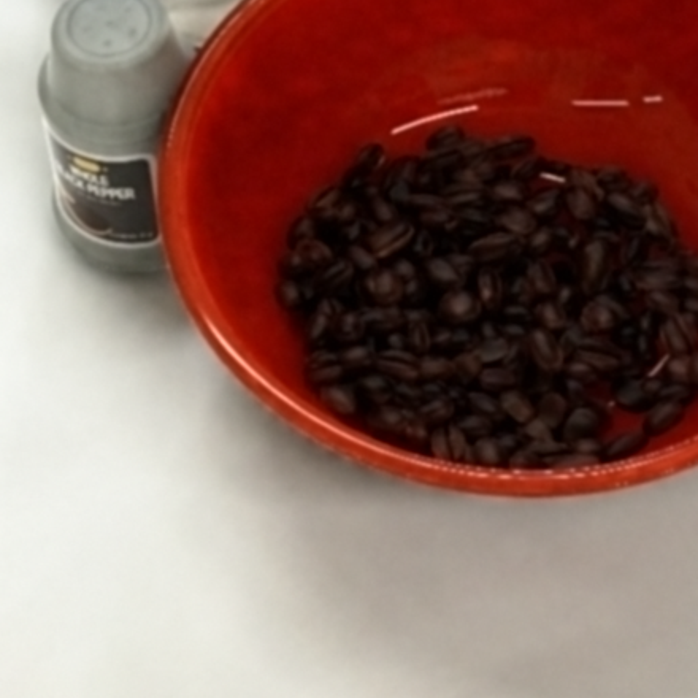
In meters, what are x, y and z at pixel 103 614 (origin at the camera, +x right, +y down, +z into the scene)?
(-0.055, 0.060, 0.499)

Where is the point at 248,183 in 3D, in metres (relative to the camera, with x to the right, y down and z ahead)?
(-0.024, -0.040, 0.526)

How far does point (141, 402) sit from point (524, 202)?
10.7cm

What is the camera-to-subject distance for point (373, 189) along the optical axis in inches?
21.36

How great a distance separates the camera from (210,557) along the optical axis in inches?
19.92

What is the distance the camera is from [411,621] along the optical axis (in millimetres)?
497

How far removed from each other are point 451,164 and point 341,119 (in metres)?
0.030

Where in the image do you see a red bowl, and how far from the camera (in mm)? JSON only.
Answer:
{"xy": [508, 15], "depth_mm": 549}

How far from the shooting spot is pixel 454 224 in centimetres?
52.7

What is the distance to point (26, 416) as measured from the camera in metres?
0.526

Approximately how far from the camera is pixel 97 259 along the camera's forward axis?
544mm

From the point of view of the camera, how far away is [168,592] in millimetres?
502

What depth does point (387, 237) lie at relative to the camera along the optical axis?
525 mm
